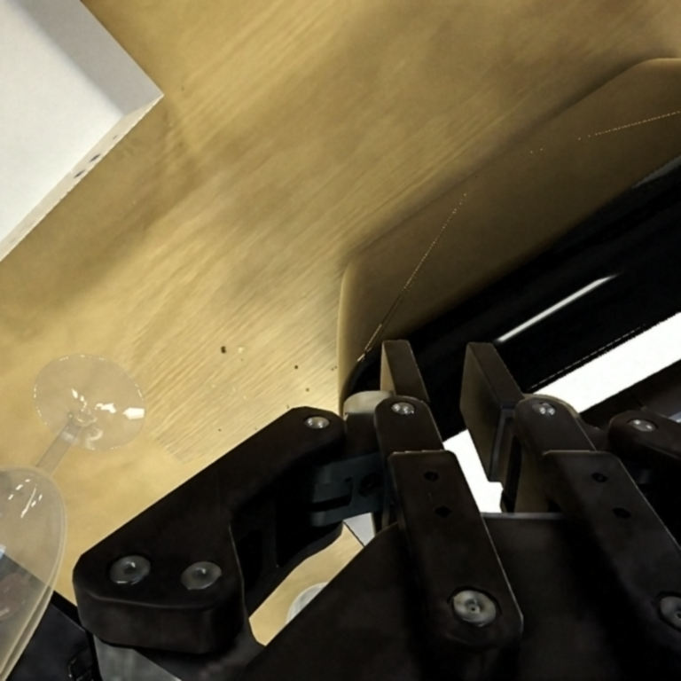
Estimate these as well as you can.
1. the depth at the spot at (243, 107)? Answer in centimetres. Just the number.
35.4
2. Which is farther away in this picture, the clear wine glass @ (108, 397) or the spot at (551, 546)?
clear wine glass @ (108, 397)
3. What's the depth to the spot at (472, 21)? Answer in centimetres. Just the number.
33.3
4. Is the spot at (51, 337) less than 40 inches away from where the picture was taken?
Yes
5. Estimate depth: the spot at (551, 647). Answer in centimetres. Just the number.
7.6
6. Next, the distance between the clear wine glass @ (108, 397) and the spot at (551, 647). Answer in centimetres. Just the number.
39.8
